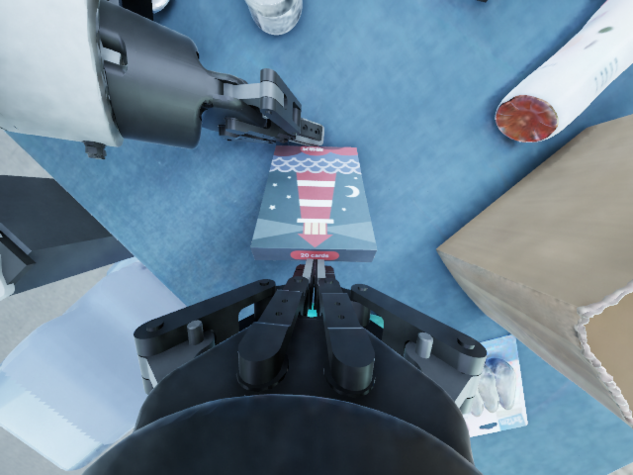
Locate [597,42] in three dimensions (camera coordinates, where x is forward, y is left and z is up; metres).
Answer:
(0.174, -0.245, 0.170)

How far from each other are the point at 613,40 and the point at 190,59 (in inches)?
13.45

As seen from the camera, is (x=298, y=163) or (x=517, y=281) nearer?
(x=517, y=281)

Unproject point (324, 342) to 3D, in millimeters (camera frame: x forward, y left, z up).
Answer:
(70, -3, -37)

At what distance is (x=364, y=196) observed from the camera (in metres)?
0.184

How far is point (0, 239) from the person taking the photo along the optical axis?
27.2 cm

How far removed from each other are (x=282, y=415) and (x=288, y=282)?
0.292 ft

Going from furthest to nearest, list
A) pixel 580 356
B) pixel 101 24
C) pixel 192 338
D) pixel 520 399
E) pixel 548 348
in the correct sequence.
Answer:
1. pixel 520 399
2. pixel 548 348
3. pixel 580 356
4. pixel 101 24
5. pixel 192 338

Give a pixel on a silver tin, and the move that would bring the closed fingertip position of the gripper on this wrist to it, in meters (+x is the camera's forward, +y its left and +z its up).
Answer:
[282, 23], offset (0.057, 0.035, 0.253)

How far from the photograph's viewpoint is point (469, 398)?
69mm

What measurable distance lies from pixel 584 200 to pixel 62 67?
353 millimetres

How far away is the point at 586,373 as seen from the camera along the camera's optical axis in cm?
13.6

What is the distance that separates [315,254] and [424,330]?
92mm

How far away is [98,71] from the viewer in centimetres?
10.5

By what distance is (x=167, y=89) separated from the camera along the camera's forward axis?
0.124 meters

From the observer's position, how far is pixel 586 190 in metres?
0.169

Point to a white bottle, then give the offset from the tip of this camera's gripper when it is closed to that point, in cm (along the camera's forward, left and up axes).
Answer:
(532, 107), offset (3.7, -20.8, 15.2)

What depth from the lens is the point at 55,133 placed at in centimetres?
11.8

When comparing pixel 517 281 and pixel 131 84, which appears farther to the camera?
pixel 517 281
